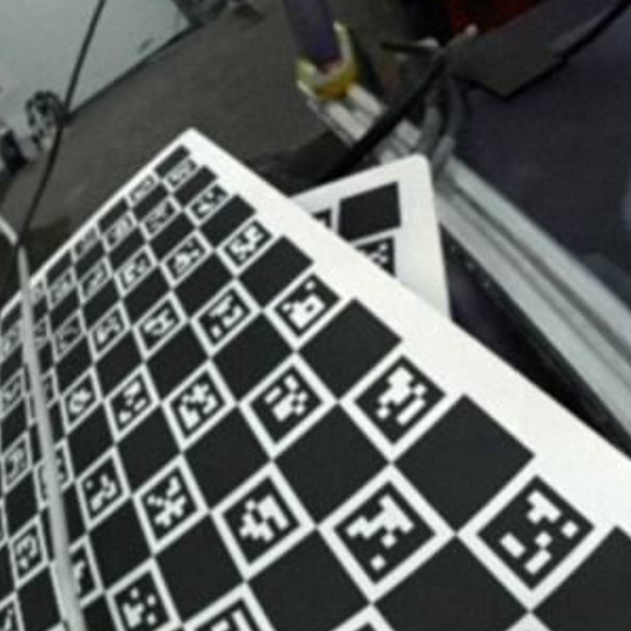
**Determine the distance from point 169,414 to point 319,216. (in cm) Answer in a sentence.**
They're about 7.6 cm apart.

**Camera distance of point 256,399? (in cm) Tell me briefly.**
Roughly 12.0 cm from the viewpoint.

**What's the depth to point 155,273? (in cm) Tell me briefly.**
Depth: 17.6 cm.

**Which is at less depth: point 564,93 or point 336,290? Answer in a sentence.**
Point 336,290 is in front.

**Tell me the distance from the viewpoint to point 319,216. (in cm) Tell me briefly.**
Close to 15.3 cm.

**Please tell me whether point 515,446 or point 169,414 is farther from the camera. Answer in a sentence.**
Point 169,414 lies farther out.

